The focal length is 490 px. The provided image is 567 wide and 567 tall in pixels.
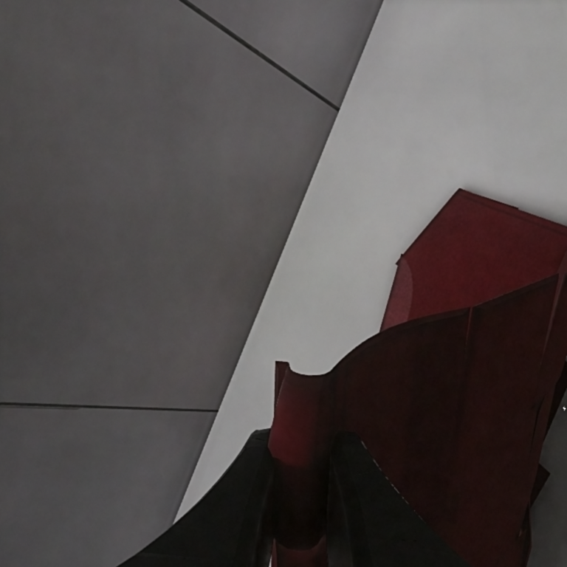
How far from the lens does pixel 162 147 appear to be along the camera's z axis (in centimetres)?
47.2

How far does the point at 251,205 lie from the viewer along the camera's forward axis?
1.834ft

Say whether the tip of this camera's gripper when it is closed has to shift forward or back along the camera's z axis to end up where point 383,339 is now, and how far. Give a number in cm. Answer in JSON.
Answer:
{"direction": "forward", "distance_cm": 1.8}

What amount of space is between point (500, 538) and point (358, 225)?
34.0 centimetres

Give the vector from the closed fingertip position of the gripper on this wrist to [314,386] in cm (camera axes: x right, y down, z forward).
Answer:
(0.2, -2.1, -1.2)

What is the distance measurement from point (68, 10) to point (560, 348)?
1.378 ft

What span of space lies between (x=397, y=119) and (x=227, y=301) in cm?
27.6

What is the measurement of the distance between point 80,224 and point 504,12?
0.43m

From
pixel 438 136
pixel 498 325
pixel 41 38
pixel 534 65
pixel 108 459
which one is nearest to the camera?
pixel 498 325

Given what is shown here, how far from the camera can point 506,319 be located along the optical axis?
18.3 cm

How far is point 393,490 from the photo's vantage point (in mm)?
87

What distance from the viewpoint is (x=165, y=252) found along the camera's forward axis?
1.686 feet

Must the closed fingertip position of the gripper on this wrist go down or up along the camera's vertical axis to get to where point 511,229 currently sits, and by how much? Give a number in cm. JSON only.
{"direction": "up", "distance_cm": 8.6}

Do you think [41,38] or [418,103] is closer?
[41,38]

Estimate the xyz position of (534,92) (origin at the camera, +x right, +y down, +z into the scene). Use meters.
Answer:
(0.210, -0.160, 0.414)

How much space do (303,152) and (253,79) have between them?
10.5 centimetres

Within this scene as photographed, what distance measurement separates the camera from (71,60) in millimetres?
401

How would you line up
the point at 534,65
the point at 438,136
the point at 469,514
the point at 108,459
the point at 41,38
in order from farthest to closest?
the point at 108,459
the point at 438,136
the point at 534,65
the point at 41,38
the point at 469,514

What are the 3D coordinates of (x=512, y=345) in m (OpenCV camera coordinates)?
(0.090, 0.024, 0.194)

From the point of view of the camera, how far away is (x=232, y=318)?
60.1 cm

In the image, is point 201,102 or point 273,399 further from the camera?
point 273,399

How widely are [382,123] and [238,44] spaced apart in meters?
0.17

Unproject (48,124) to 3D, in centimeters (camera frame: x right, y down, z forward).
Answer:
(-19.4, -13.1, 40.8)

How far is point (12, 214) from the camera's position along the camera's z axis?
416 millimetres

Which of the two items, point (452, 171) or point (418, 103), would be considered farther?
point (418, 103)

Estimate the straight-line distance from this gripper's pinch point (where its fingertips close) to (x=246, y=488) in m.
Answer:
0.03

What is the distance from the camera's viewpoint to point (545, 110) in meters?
0.40
